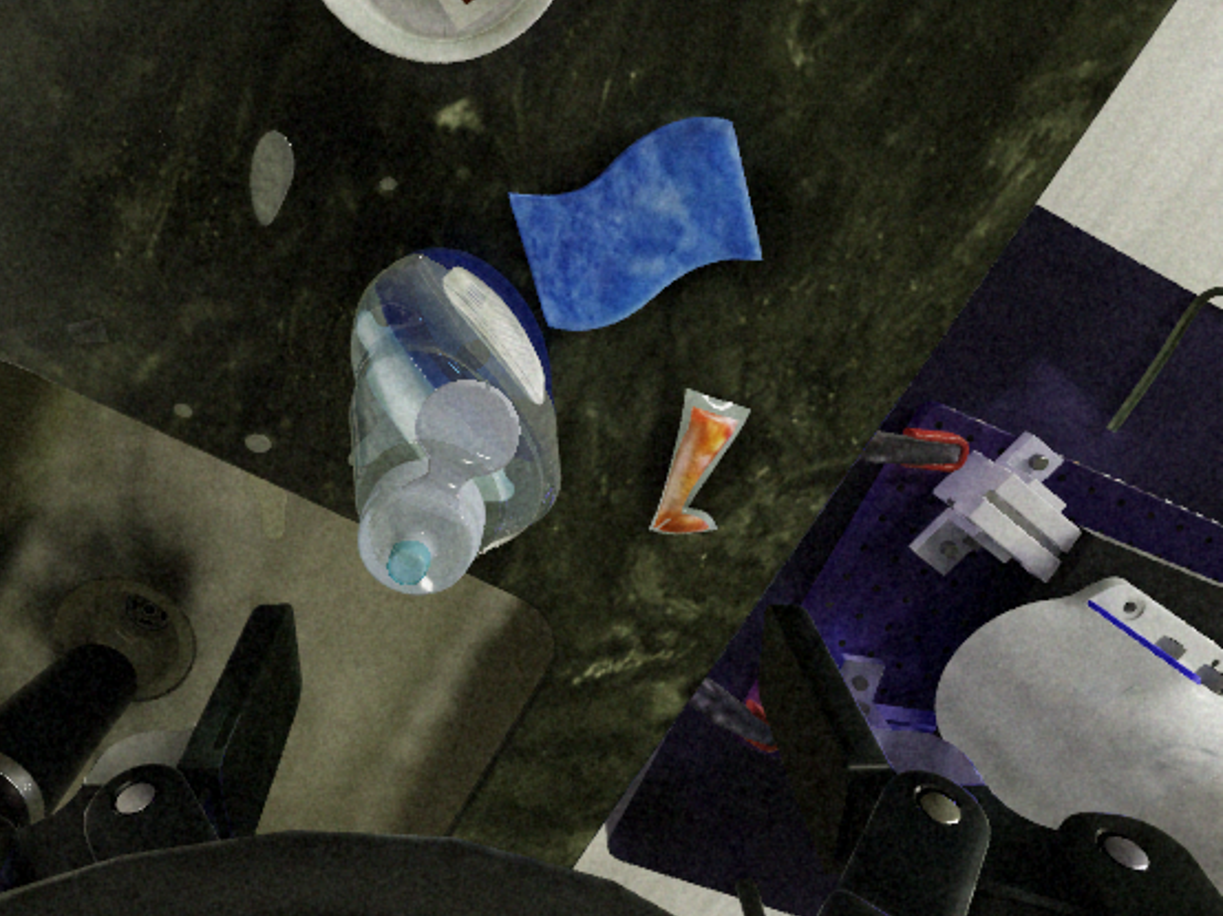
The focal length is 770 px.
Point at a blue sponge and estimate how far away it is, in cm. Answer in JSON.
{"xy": [586, 261], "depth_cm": 37.5}
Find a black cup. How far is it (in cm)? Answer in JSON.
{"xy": [9, 738], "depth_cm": 50.5}
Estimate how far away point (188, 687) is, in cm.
64.5
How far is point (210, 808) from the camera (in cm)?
10.4
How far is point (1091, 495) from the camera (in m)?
0.547
